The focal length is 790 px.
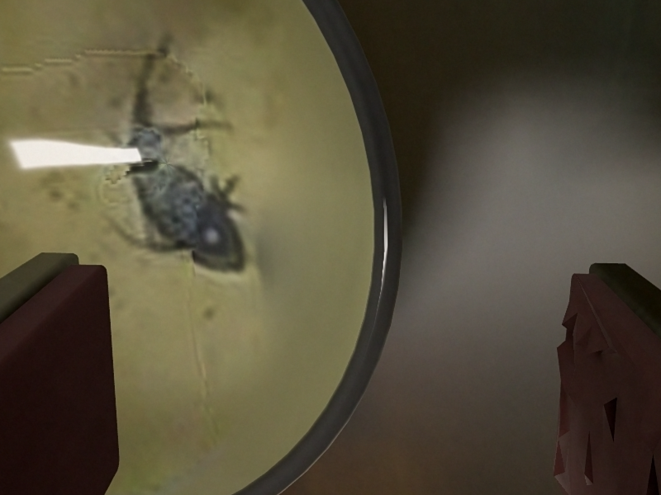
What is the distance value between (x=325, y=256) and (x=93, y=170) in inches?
2.15

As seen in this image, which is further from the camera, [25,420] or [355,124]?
[355,124]

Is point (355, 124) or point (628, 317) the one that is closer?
point (628, 317)

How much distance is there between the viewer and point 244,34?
14.5 centimetres

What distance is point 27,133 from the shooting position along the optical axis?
0.164 m

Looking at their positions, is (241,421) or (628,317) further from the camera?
(241,421)

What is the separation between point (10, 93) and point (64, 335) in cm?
11.3

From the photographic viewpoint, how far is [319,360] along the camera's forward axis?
5.51 inches

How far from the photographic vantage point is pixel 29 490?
0.188ft

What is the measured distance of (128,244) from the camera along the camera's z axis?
169 mm

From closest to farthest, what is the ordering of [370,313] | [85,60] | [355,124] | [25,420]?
[25,420] < [370,313] < [355,124] < [85,60]

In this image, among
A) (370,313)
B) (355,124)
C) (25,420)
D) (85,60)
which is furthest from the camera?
(85,60)

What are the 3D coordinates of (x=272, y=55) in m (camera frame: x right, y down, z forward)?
(-0.010, -0.035, 0.144)

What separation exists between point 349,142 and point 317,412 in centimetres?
4.7

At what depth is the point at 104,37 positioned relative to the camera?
15.5cm

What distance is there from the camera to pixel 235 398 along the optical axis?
153mm

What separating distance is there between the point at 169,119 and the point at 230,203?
0.068 ft

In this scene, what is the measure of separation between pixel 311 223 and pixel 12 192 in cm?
6.4

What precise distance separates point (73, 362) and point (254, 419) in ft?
0.268

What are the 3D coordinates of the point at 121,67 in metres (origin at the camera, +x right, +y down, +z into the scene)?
(-0.041, -0.035, 0.158)

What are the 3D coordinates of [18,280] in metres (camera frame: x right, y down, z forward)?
(-0.026, 0.003, 0.067)

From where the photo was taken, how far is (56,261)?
0.072m

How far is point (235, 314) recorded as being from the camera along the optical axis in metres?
0.161
